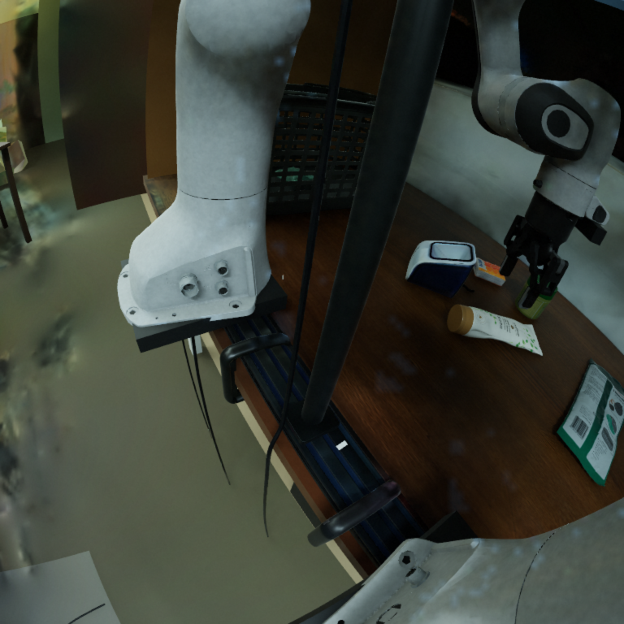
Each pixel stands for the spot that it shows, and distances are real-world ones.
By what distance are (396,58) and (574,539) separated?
0.232 m

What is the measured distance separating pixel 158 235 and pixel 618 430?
0.804m

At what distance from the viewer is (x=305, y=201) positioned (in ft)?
2.206

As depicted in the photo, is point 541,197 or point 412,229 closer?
point 541,197

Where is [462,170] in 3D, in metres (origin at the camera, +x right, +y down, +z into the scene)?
(0.455, -0.428, 0.840)

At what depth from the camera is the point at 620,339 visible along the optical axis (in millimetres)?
554

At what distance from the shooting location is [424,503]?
0.965 ft

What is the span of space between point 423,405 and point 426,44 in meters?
0.387

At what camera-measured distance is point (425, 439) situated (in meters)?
0.354

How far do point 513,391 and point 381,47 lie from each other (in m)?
1.112

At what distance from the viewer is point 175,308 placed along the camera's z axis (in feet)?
1.231

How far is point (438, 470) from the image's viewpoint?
12.80 inches

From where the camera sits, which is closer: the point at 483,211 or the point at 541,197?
the point at 541,197

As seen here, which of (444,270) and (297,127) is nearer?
(444,270)

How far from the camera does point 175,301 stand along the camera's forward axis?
1.220 ft

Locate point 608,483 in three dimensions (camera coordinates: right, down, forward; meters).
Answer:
(0.471, 0.272, 0.305)

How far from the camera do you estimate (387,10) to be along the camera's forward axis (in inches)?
28.47
